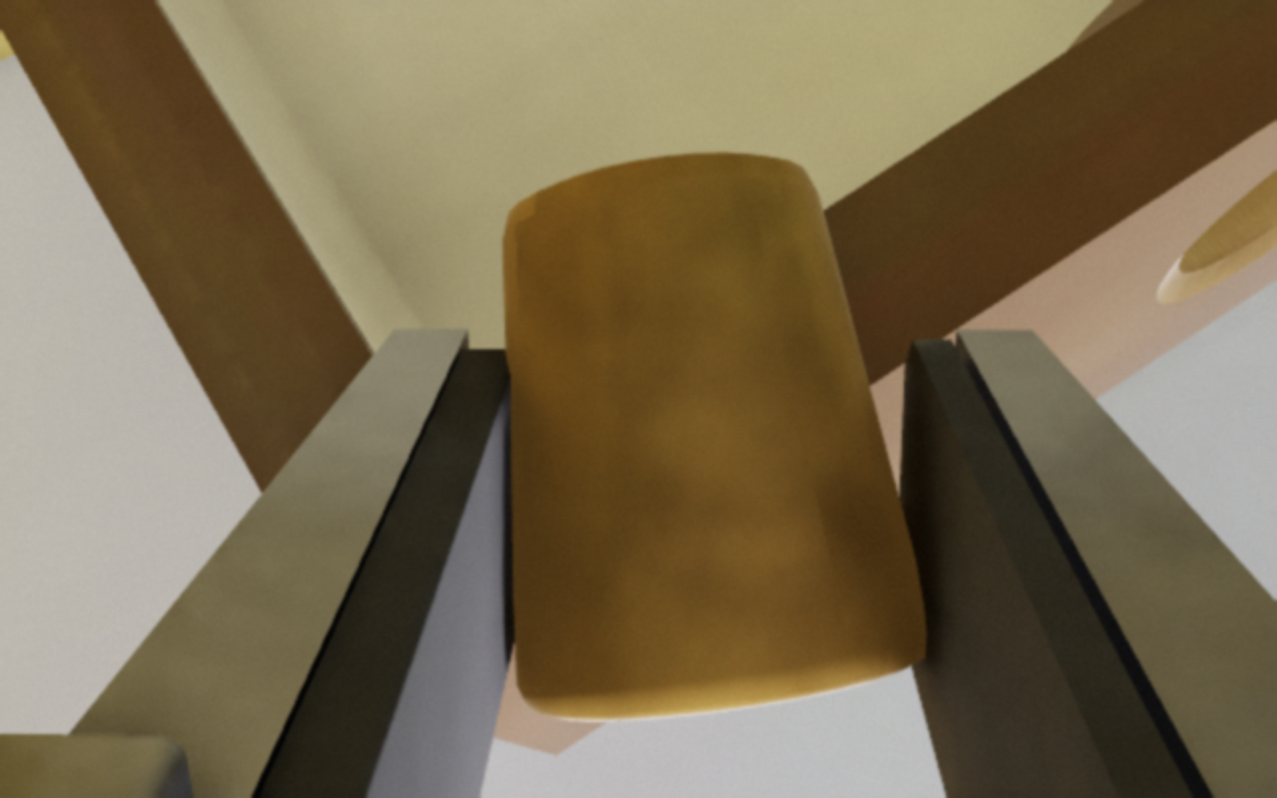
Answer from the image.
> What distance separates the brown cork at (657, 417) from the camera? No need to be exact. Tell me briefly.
The brown cork at (657, 417) sits about 6 cm away.
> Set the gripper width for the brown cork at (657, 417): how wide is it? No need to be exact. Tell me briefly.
roughly 2 cm
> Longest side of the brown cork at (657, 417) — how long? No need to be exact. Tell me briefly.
About 3 cm.
